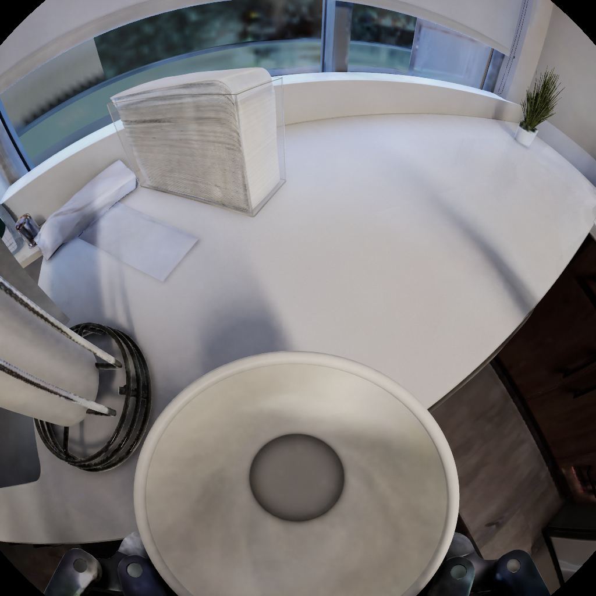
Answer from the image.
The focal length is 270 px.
Compared with the flat white paper sheet at pixel <159, 244>, is the black wire paper towel stand at pixel <116, 336> closer to the camera?
(A) No
(B) Yes
B
What's the distance from my viewpoint to the green grass plant at pixel <538, 110>?
(A) 4.011 m
(B) 0.997 m
(C) 0.497 m
(D) 1.999 m
C
Please tell me the depth of the spot at <347, 168> as seen from the camera.
(A) 0.423 m
(B) 0.664 m
A
What's the distance to the spot at <453, 306> from the camera position?
(A) 0.104 m
(B) 0.462 m
(C) 0.280 m
(D) 0.170 m
C
the spot at <327, 17> further than 0.24 m from cam
(A) Yes
(B) No
A
which is deeper the spot at <361, 266> or the spot at <118, 475>
(A) the spot at <118, 475>
(B) the spot at <361, 266>
B
So how far away from us is the spot at <284, 246> in this picture?
(A) 0.629 m
(B) 0.324 m
B
